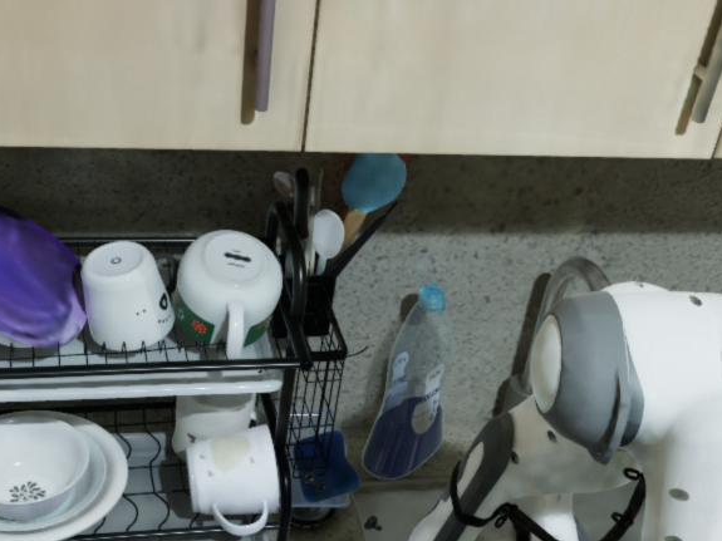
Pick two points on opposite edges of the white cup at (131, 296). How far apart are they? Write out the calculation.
Actual span ~ 9.1 cm
Opposite edges: (84, 292), (169, 300)
Apparent span = sqrt((169 - 84)**2 + (300 - 292)**2) = 85 px
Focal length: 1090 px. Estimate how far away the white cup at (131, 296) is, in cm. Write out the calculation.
Distance from the camera = focal length * actual span / apparent span = 1090 * 9.1 / 85 = 116.7 cm
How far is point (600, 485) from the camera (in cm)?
91.2
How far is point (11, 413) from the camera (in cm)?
136.0
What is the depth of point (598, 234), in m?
1.45
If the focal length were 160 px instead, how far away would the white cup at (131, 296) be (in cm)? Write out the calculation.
Distance from the camera = focal length * actual span / apparent span = 160 * 9.1 / 85 = 17.1 cm
